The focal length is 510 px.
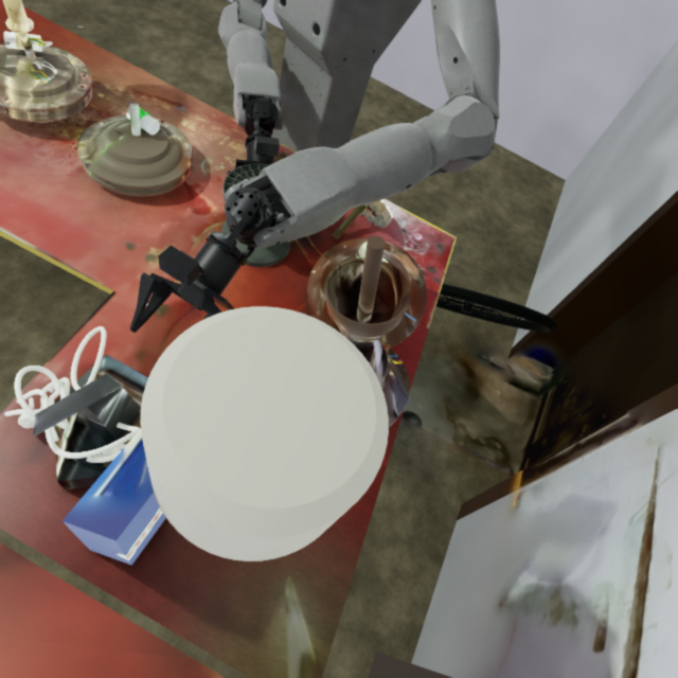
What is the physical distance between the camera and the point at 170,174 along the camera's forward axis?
1.022m

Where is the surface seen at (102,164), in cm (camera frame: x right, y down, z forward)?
(-45.9, -33.7, 98.3)

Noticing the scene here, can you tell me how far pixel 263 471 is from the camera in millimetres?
450

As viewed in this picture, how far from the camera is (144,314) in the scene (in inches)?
27.22

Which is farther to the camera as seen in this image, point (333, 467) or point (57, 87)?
point (57, 87)

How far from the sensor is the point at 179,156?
1046mm

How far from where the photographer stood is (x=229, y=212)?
0.682 meters

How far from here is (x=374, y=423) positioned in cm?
50.4

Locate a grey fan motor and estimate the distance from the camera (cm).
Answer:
[34, 68], 101.3 cm

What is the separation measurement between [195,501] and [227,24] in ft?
3.986

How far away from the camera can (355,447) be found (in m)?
0.485

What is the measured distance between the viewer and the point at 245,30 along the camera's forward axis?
3.950ft

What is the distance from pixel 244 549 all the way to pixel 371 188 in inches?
20.92

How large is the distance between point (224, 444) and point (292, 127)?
1.213 metres

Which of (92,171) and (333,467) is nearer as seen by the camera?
(333,467)

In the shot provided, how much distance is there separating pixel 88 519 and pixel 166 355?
203 mm

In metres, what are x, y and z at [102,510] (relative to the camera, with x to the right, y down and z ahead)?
(-0.255, 0.184, 0.546)

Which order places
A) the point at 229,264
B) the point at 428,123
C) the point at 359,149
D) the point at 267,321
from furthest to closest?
the point at 428,123 > the point at 359,149 > the point at 229,264 > the point at 267,321

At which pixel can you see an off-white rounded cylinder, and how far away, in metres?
[220,427], 0.461 metres
